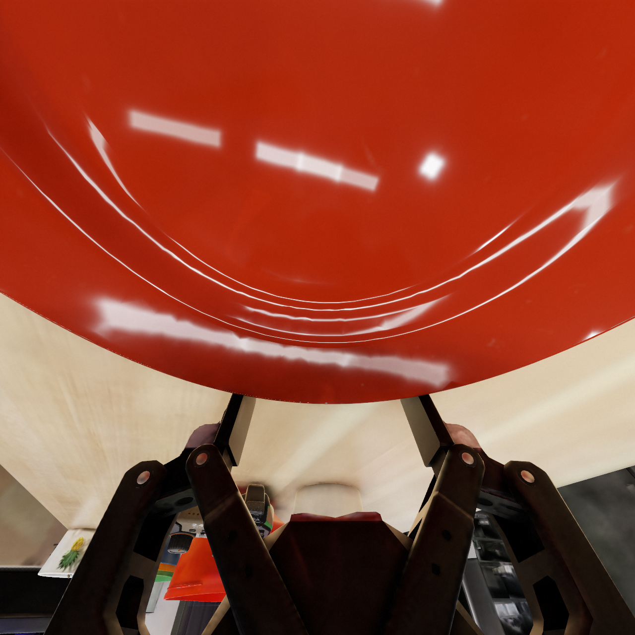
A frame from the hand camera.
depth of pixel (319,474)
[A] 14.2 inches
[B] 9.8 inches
B
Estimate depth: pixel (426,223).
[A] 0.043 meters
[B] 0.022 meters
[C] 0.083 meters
C
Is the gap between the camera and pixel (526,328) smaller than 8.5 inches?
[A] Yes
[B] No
A
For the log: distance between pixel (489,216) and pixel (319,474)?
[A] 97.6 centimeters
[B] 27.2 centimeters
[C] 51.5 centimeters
B
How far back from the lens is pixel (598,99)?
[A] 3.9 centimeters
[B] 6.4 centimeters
B
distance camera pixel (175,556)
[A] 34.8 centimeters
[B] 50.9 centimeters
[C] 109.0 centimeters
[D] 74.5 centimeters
A
